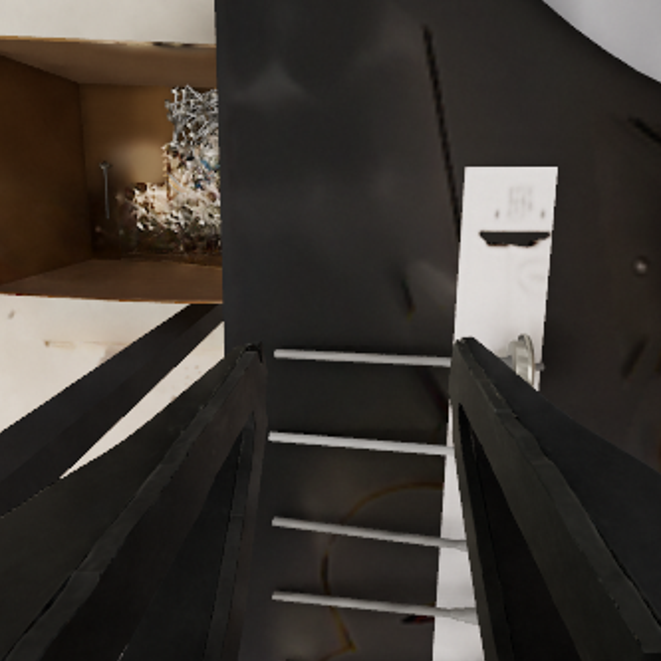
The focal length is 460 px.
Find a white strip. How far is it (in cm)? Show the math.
Position in the image: (485, 308)
Endpoints: (458, 258), (549, 265)
Apparent span = sqrt((549 - 458)**2 + (265 - 258)**2) = 91 px
Actual span ~ 4.7 cm
Distance = focal length * actual span / apparent span = 460 * 4.7 / 91 = 23.8 cm
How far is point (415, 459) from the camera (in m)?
0.261
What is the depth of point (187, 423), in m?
0.065
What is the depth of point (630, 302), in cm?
24.3
